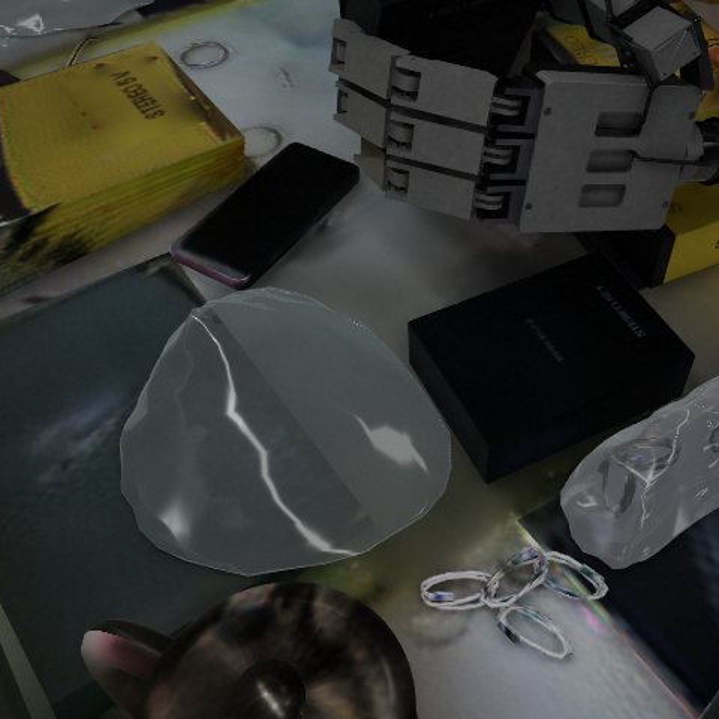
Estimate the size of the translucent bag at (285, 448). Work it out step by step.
True size: about 19.8 cm
Opposite edges: (149, 379), (420, 517)
Apparent size = sqrt((420 - 149)^2 + (517 - 379)^2) = 304 px
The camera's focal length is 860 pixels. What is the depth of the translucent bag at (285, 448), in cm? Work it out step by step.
Distance from the camera = focal length * true size / apparent size = 860 * 19.8 / 304 = 56.0 cm
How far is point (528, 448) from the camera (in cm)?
58.8
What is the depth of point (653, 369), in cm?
60.4
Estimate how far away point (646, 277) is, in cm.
72.3
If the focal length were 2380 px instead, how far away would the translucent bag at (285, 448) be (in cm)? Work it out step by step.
Distance from the camera = focal length * true size / apparent size = 2380 * 19.8 / 304 = 155.0 cm
